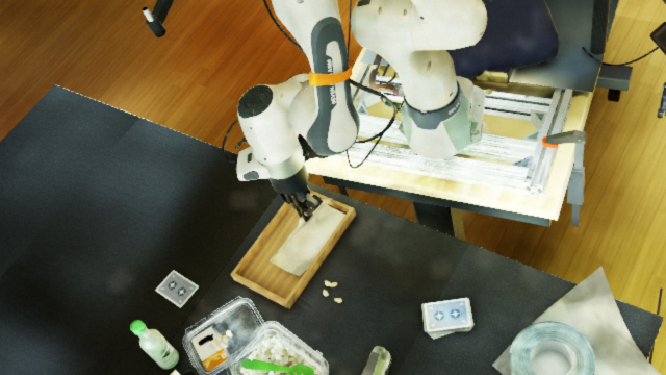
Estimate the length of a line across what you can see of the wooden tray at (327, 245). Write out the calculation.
True size ≈ 25.9 cm
Edges: (286, 304), (352, 211)
Apparent size = √((352 − 286)² + (304 − 211)²) = 114 px
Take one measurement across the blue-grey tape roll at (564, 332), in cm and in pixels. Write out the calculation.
True size ≈ 14.7 cm
Edges: (509, 347), (592, 347)
Apparent size = 592 − 509 = 83 px
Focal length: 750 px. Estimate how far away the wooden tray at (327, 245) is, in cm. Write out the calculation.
Distance from the camera = focal length × true size ÷ apparent size = 750 × 25.9 ÷ 114 = 170.4 cm
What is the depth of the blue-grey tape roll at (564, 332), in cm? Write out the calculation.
Distance from the camera = focal length × true size ÷ apparent size = 750 × 14.7 ÷ 83 = 132.8 cm
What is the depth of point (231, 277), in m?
1.696
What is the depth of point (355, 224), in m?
1.706
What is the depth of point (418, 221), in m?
1.821
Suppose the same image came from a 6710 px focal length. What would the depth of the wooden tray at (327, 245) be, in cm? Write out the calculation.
Distance from the camera = focal length × true size ÷ apparent size = 6710 × 25.9 ÷ 114 = 1524.5 cm
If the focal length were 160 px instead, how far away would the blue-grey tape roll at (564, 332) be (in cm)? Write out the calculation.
Distance from the camera = focal length × true size ÷ apparent size = 160 × 14.7 ÷ 83 = 28.3 cm
